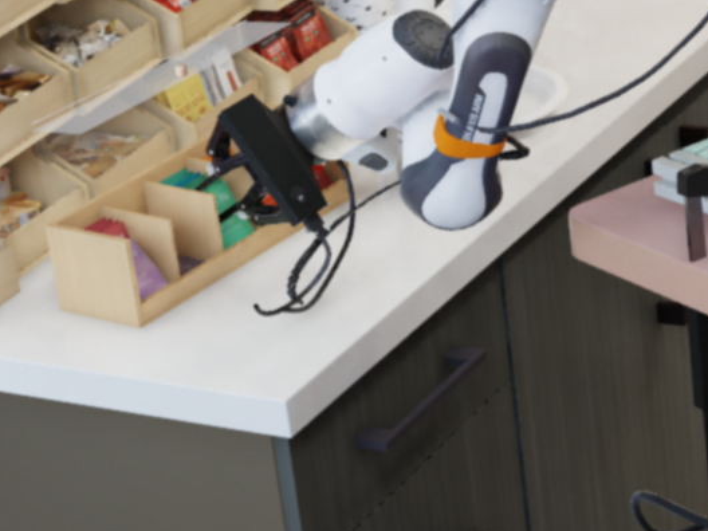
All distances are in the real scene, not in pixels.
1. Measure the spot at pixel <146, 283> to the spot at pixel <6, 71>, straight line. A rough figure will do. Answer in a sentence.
In the real scene, the spot at pixel <146, 283> and the spot at pixel <6, 71> are separated by 0.3 metres, point to point.
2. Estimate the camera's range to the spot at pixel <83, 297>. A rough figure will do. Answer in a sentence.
From where the picture was taken, the spot at pixel <83, 297> is about 2.8 metres away.
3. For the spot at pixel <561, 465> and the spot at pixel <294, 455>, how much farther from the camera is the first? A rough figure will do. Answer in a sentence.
The spot at pixel <561, 465> is farther from the camera than the spot at pixel <294, 455> by 0.5 metres.
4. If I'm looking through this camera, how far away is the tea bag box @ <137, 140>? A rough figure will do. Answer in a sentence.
Seen from the camera, the tea bag box @ <137, 140> lies at a depth of 2.9 metres.
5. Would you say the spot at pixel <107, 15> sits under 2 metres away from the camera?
no
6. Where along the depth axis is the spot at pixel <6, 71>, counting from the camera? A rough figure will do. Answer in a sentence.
Seen from the camera, the spot at pixel <6, 71> lies at a depth of 2.9 metres.
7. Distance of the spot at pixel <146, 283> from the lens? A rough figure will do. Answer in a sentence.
In this image, the depth of the spot at pixel <146, 283> is roughly 2.8 metres.
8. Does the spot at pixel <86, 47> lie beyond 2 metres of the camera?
yes
